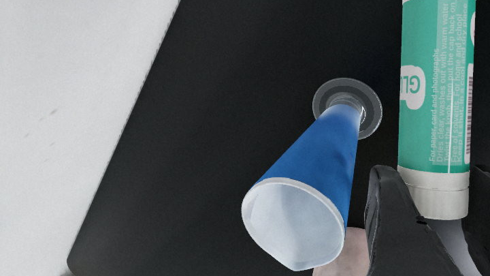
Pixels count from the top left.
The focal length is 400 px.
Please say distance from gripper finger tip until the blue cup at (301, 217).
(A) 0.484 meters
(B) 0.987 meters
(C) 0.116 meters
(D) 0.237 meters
C
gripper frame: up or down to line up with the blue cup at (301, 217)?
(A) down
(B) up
A
